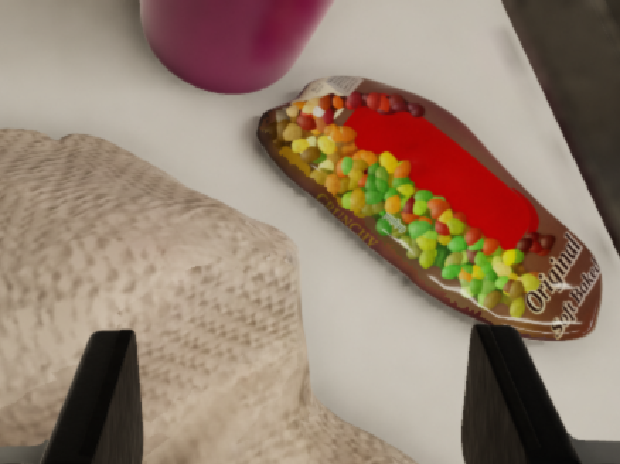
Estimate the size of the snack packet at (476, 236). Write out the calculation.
Physical size ≈ 12.4 cm
Edges: (303, 88), (589, 333)
Size in pixels = √((589 - 303)² + (333 - 88)²) = 377 px
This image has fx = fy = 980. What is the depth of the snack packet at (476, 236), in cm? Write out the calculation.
Distance from the camera = focal length × physical size / size in pixels = 980 × 12.4 / 377 = 32.2 cm
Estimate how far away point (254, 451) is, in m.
0.26
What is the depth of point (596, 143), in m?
0.36
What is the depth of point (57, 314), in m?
0.23
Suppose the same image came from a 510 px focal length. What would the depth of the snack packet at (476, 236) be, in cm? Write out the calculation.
Distance from the camera = focal length × physical size / size in pixels = 510 × 12.4 / 377 = 16.8 cm
